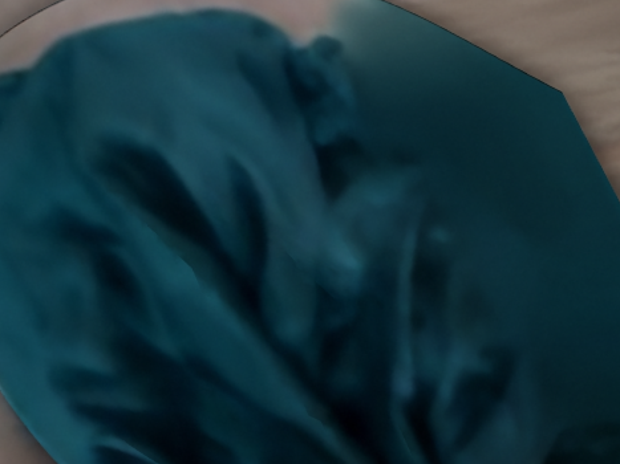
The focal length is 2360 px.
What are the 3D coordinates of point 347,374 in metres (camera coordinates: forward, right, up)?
(0.685, 0.011, -0.041)

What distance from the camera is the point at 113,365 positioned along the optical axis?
691mm

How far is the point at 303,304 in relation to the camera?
0.69 m

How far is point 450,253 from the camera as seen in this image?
0.69 m

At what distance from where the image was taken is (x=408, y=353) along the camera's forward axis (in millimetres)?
680

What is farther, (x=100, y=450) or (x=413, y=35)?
(x=413, y=35)

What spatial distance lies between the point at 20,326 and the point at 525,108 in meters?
0.17

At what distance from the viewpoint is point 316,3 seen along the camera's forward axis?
29.22 inches

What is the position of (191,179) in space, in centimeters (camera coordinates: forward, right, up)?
(71.2, -3.6, 1.6)

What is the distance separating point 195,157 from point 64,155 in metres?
0.04

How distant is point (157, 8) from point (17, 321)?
111mm

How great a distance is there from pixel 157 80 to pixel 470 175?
10.1 centimetres

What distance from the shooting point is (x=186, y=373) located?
0.70 meters

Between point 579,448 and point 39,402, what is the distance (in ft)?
0.53

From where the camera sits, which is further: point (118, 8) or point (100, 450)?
point (118, 8)

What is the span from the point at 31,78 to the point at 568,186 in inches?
6.67

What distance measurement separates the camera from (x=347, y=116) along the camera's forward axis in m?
0.71

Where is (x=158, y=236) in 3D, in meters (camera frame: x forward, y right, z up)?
(0.692, -0.044, -0.001)

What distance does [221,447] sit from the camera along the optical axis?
687 millimetres

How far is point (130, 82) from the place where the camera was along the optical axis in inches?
28.68
